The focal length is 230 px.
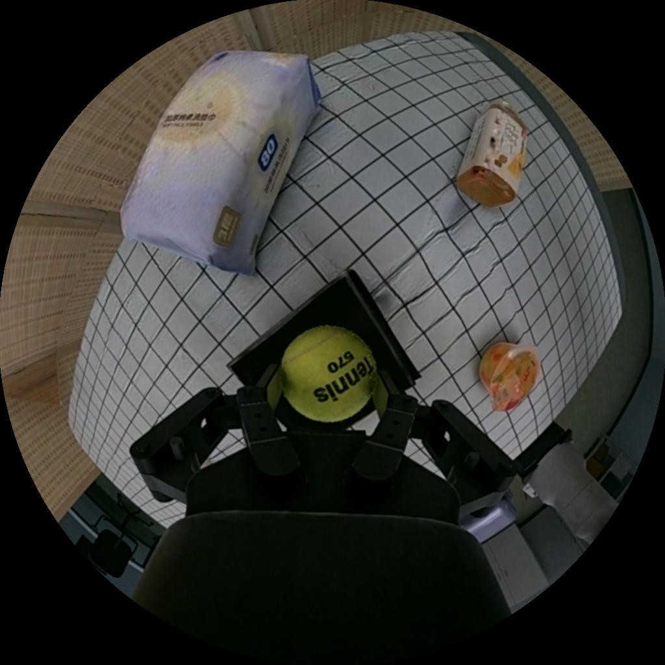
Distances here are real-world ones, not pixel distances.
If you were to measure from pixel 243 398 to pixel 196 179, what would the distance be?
0.158 meters

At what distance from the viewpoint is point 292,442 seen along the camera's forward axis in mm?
74

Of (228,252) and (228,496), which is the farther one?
(228,252)

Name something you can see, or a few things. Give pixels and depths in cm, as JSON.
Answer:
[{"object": "drink bottle", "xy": [489, 139], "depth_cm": 13.9}, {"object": "yellow tennis ball", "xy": [346, 377], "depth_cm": 13.0}, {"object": "orange fruit jelly cup", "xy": [510, 378], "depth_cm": 20.8}]

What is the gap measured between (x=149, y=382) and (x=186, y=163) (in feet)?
0.995

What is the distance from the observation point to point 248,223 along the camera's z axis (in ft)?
0.577

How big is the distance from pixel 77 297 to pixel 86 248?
0.221 m

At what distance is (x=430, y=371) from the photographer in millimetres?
261

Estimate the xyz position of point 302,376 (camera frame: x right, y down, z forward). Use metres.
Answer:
(-0.017, 0.026, 0.131)

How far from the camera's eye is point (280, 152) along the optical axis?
0.162m

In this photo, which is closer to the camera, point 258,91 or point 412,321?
point 258,91

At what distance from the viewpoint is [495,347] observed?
24.0cm

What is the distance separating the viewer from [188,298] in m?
0.238

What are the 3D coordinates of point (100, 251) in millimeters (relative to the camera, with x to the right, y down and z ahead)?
(-605, -211, 353)

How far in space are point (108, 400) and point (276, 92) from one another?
0.535m

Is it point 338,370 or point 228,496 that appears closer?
point 228,496

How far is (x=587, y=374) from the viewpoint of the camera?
27.4 centimetres

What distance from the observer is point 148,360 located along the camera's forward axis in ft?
0.848
